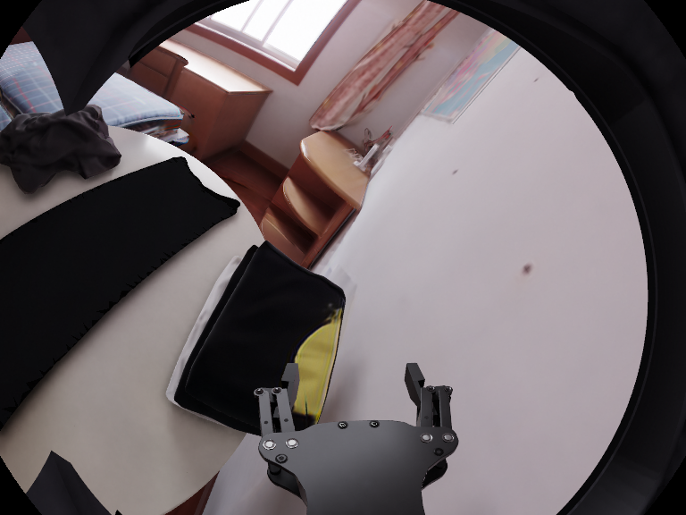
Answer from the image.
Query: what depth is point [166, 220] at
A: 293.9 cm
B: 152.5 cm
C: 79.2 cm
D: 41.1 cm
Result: D
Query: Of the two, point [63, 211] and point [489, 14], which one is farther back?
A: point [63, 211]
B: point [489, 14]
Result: A
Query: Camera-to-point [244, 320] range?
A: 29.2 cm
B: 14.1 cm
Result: A
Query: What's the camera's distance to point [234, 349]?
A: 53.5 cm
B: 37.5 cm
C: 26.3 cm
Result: C
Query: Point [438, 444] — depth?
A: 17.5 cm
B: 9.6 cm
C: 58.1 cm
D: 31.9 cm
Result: B
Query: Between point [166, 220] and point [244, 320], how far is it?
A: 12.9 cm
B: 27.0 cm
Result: B
